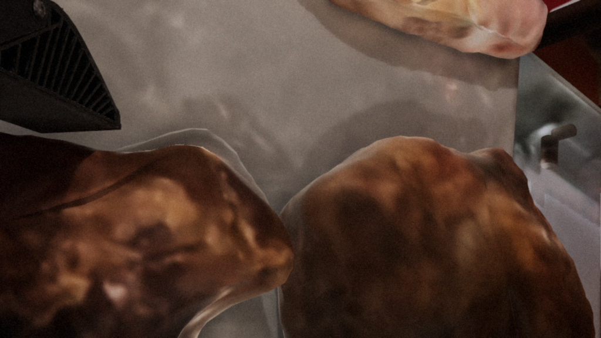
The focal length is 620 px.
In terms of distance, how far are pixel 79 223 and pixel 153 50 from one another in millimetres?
100

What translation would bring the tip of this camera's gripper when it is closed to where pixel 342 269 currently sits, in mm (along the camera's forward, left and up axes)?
(23, -79, -6)

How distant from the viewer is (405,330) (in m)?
0.215

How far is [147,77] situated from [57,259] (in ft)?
0.317

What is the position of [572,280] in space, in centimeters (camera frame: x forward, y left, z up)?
(28.5, -12.5, -5.1)

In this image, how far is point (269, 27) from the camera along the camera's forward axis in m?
0.288

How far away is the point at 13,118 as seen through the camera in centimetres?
17.1

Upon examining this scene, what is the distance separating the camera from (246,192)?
0.660 ft

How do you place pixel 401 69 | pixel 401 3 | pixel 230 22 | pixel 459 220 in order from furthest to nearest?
pixel 401 69 → pixel 401 3 → pixel 230 22 → pixel 459 220

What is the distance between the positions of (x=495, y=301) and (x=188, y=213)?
0.128 meters

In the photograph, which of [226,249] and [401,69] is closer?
[226,249]

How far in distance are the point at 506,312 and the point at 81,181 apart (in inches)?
6.56

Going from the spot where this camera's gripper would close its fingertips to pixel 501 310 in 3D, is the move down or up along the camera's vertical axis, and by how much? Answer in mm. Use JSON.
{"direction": "down", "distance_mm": 26}

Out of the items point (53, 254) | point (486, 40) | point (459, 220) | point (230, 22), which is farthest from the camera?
point (486, 40)

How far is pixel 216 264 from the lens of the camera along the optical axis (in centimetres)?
18.5

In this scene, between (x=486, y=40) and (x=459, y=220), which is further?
(x=486, y=40)

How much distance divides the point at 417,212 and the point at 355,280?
3.7 cm

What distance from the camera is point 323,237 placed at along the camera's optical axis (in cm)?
21.9

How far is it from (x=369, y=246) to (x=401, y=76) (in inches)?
5.86

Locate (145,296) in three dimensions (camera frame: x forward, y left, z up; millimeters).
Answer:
(176, 44, -36)

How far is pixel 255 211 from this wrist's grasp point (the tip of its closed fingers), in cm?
5.2

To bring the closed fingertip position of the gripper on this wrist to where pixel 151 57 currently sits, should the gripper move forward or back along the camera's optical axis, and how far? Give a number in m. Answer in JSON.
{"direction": "forward", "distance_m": 0.053}

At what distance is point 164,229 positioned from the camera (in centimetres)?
17.8

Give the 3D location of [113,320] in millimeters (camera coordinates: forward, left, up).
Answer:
(172, 52, -42)

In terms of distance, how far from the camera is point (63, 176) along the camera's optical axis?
0.169 meters

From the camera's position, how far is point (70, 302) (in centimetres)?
16.8
